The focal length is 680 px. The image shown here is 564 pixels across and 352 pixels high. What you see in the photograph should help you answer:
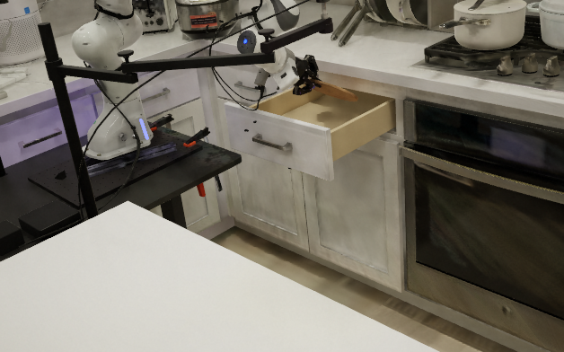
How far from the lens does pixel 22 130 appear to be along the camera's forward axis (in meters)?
2.251

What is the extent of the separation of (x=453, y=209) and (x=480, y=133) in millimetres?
284

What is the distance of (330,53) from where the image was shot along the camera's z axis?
228.9cm

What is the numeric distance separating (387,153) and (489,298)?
0.555m

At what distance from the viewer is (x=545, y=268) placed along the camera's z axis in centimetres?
193.1

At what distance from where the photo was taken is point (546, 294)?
1.963m

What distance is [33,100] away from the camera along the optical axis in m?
2.226

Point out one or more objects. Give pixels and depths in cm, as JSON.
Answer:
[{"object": "hob knob", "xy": [506, 63], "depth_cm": 189.4}, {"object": "white pot", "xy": [500, 27], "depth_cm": 192.5}, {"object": "pan", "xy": [358, 6], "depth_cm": 250.9}]

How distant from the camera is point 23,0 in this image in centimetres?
250.1

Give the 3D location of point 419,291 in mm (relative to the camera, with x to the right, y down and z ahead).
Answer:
(472, 395, 2331)

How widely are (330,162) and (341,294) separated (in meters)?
0.866

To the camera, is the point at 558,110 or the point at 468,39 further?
the point at 468,39

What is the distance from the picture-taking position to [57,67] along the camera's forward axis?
1579 mm

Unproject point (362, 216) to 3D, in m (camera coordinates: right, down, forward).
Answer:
(0.286, 0.145, 2.419)

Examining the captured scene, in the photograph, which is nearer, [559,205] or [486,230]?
[559,205]

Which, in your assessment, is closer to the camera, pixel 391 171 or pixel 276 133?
pixel 276 133

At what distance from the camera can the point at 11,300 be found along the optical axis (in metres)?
1.163

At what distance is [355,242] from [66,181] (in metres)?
1.053
